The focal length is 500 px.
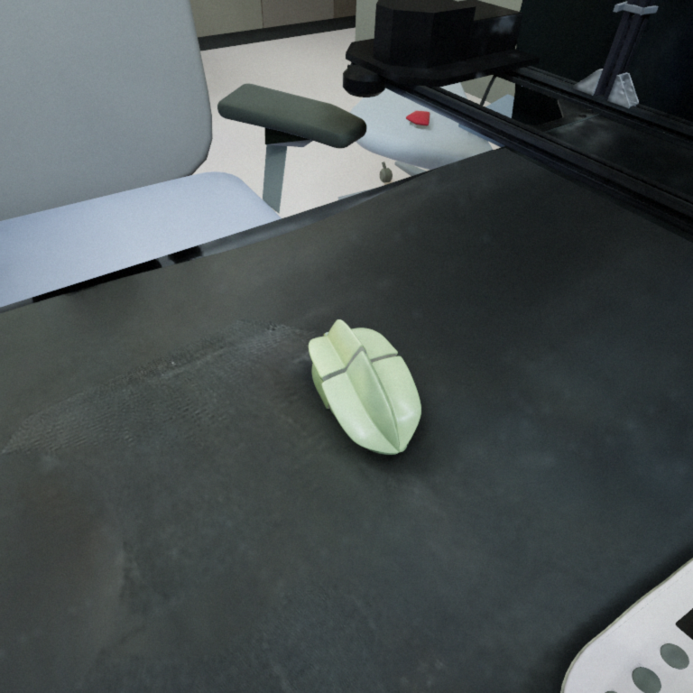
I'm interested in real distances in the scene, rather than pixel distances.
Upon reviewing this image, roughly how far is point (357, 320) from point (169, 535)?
0.549 ft

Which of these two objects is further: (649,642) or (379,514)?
(379,514)

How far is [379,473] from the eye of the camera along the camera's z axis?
0.244 metres

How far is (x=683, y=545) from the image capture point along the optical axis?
0.223 meters

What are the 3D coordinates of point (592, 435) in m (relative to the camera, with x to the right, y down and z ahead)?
(0.131, 0.047, 0.264)

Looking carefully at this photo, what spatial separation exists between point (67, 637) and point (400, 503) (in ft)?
0.474

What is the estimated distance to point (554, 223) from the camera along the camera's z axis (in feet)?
1.359

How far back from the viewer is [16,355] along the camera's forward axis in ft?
0.956

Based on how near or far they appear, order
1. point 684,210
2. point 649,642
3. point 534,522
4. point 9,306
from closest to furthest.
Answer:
1. point 649,642
2. point 534,522
3. point 9,306
4. point 684,210

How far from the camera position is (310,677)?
18.4 cm

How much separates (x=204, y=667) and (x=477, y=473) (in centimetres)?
14.5

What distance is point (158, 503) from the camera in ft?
0.753

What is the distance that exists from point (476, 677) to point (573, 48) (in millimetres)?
717

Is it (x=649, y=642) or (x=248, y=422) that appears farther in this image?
(x=248, y=422)

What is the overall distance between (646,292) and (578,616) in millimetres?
242

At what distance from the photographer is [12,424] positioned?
0.845 feet

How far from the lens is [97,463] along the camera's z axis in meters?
0.243

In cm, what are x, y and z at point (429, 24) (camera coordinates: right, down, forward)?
(9.6, -37.4, 57.6)

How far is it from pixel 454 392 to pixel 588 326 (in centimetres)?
11.4

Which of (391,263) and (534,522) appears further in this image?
(391,263)

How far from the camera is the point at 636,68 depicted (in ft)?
1.882

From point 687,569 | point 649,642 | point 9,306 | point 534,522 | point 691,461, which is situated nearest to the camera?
point 649,642

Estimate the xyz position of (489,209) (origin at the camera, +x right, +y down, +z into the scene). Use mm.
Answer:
(123, -118, 427)
